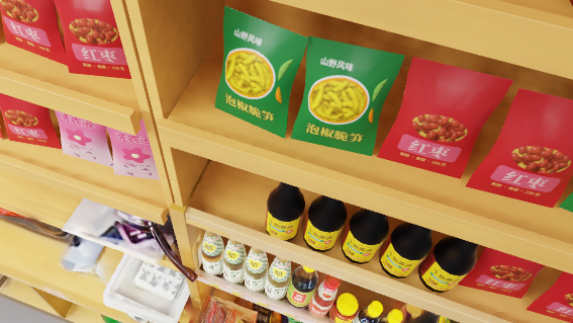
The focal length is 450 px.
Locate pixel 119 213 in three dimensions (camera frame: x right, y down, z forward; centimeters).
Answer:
(-46.3, 14.3, 124.9)

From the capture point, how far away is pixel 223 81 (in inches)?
27.27

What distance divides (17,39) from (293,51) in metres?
0.502

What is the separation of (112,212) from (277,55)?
34.44 inches

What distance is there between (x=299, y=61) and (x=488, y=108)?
10.30 inches

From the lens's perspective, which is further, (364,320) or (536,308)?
(364,320)

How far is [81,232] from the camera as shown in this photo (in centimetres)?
125.5

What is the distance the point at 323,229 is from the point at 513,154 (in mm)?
373

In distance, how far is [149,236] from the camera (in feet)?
4.168

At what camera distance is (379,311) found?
1095 mm

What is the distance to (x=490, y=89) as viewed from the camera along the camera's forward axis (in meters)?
0.596

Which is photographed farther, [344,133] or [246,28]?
[344,133]

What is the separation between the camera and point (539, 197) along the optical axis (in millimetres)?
673

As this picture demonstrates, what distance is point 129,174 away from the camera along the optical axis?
1025 millimetres

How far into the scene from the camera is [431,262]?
88.4 cm

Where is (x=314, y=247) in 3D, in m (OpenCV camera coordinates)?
(0.059, 0.179, 0.944)
